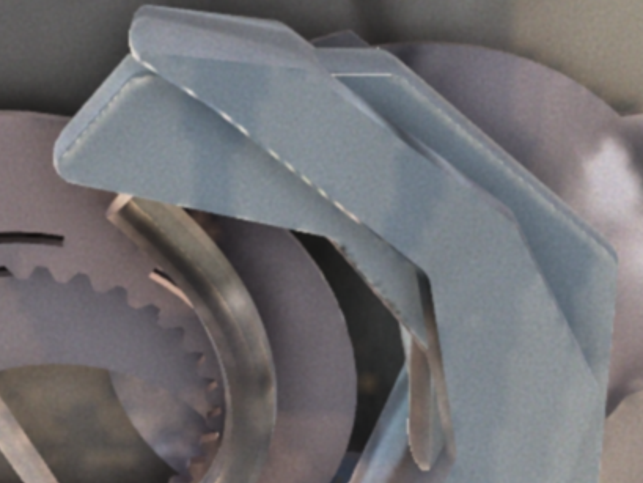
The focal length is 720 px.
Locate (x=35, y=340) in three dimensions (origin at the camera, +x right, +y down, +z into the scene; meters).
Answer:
(-0.048, 0.017, 0.119)

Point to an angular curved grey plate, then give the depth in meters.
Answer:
[244, 90], 0.078 meters

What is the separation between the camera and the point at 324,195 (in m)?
0.086

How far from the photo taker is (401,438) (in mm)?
125

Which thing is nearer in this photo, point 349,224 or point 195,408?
point 349,224

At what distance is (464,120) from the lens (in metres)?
0.090

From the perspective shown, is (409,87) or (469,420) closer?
(409,87)

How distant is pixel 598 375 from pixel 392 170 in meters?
0.052

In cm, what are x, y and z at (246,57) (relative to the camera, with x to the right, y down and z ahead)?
(-0.8, -2.0, 7.7)

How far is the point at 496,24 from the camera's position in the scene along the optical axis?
0.356 feet

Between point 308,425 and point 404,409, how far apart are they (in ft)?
0.060

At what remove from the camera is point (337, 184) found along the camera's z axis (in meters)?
0.085

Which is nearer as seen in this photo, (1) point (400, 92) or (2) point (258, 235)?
(1) point (400, 92)

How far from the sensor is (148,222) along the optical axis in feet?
0.316

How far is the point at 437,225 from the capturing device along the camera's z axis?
0.090 metres

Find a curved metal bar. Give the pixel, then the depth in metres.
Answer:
(214, 296), 0.103 metres

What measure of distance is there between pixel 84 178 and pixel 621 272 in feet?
0.313

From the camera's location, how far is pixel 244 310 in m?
0.106
